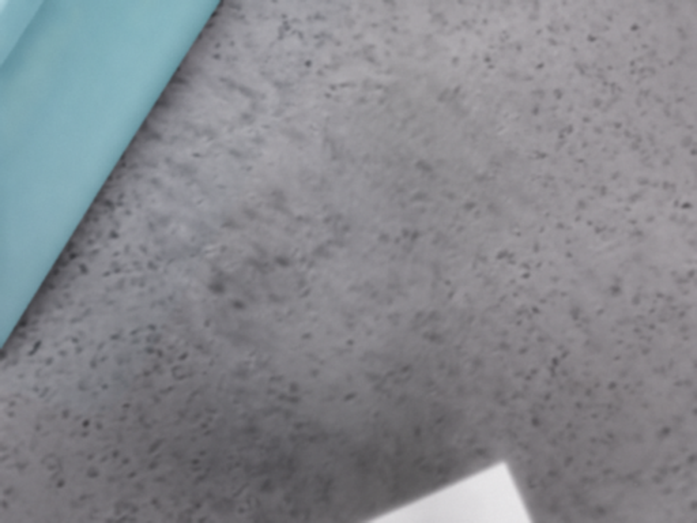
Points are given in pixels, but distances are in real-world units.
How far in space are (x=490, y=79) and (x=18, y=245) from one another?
139 mm

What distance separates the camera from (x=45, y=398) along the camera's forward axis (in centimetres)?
21.2

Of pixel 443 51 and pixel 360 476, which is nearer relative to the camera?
pixel 360 476

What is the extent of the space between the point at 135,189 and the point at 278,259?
4.5 centimetres

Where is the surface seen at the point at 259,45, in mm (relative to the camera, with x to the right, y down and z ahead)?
(-26, -64, 233)

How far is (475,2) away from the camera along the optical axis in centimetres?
23.8

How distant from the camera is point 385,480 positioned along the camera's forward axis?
21.0 cm

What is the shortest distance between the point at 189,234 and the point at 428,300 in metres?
0.069

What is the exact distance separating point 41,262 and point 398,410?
10.2 cm

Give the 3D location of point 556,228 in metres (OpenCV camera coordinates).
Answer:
(0.059, -0.010, 0.225)

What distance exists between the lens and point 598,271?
22.3cm

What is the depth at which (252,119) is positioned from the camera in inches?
9.00

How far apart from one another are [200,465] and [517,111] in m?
0.135

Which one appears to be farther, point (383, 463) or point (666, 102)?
point (666, 102)

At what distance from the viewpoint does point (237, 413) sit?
0.213m

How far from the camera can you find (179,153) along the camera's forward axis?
0.741ft

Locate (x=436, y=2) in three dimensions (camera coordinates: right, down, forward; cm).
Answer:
(2.6, -7.8, 23.8)

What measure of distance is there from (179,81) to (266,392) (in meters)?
0.094

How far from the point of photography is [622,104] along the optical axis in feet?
0.766

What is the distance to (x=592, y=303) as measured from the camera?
0.727 feet
